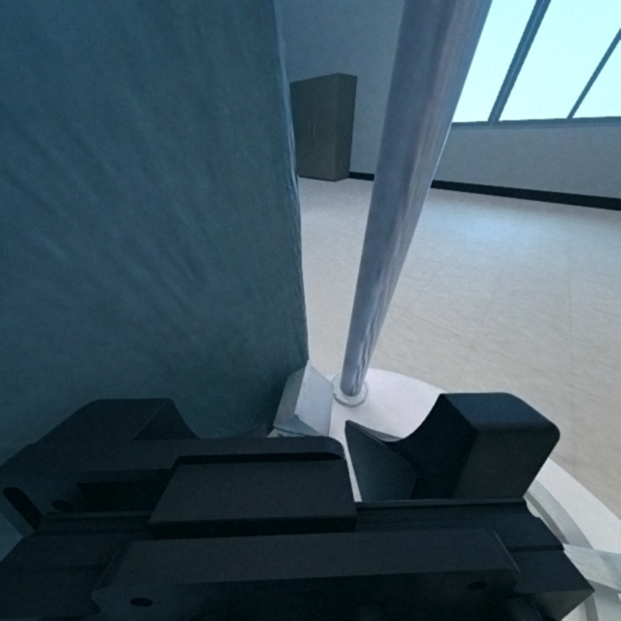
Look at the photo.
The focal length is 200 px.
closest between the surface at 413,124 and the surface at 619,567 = surface at 413,124
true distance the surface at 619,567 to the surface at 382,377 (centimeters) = 17.0
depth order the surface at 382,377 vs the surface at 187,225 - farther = surface at 382,377
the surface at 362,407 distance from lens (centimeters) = 21.4
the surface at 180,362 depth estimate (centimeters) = 9.2
